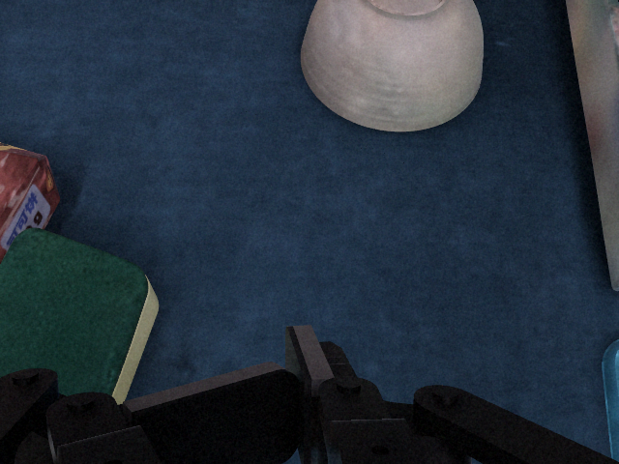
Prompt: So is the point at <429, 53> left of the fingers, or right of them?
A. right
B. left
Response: A

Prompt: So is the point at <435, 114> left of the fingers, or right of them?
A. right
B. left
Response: A

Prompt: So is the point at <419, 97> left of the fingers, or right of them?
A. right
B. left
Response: A

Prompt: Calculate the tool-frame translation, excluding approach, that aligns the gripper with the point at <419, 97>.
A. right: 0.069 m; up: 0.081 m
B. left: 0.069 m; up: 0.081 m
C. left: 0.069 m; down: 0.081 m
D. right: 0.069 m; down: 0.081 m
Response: A

